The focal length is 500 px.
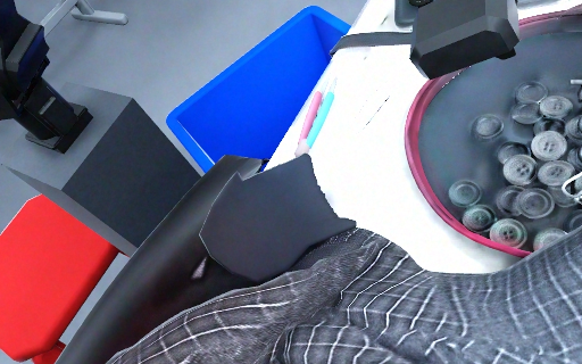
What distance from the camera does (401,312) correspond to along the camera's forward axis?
30.7 cm

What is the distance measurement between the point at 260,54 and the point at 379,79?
2.242 feet

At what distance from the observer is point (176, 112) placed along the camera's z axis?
1.101 meters

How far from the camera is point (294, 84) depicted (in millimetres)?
1231

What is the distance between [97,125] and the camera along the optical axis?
608mm

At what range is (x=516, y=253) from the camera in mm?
336

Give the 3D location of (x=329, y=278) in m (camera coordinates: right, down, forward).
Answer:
(0.026, 0.065, 0.340)

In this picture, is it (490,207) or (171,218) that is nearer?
(490,207)

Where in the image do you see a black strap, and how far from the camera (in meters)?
(389, 40), 0.509 meters

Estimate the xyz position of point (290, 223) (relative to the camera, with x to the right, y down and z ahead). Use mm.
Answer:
(0, 34, 403)

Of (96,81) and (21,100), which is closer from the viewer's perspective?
(21,100)

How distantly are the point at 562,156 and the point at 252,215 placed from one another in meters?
0.245

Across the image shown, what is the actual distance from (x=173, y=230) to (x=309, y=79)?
0.759 m

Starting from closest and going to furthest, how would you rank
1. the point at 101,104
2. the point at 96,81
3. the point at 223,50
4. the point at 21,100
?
the point at 21,100 → the point at 101,104 → the point at 223,50 → the point at 96,81

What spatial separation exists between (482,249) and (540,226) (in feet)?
0.141

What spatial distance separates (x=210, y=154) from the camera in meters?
1.208

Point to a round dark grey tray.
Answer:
[441,157]

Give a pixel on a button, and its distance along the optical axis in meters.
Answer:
(485, 131), 0.410 meters

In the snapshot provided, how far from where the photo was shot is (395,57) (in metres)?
0.498

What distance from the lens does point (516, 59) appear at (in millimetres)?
441
